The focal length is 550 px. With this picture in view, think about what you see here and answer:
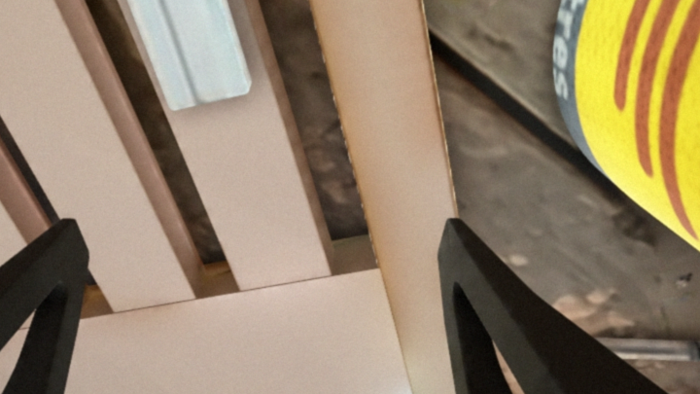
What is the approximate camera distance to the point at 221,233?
0.777 feet

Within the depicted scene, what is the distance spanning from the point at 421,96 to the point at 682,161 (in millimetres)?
83

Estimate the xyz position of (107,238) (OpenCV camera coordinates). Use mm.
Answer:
(-108, 19, 239)

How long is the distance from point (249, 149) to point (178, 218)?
0.06 meters

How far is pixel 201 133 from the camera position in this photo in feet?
0.70

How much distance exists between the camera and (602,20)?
189 millimetres

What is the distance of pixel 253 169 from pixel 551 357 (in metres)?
0.15

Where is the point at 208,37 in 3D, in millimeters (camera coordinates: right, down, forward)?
(-47, -53, 180)

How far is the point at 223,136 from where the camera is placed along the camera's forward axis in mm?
214

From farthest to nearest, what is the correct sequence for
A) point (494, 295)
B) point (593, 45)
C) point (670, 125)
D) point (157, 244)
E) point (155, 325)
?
point (155, 325) > point (157, 244) > point (593, 45) > point (670, 125) > point (494, 295)

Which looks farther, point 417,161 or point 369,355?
point 369,355

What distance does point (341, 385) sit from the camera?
28.1cm

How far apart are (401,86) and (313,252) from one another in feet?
0.27

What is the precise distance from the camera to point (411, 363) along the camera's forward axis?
0.27m

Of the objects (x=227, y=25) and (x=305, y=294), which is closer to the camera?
(x=227, y=25)

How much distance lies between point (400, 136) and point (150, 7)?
0.326ft

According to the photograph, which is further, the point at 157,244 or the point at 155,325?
the point at 155,325

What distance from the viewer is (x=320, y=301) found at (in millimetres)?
254

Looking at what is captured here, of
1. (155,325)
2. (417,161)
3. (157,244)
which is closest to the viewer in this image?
(417,161)

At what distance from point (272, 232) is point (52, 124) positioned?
0.326ft

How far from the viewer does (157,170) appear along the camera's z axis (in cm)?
24.0

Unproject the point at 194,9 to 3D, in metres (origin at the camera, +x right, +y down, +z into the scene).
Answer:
(-0.050, -0.061, 0.175)

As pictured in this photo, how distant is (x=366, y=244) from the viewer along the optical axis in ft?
0.86
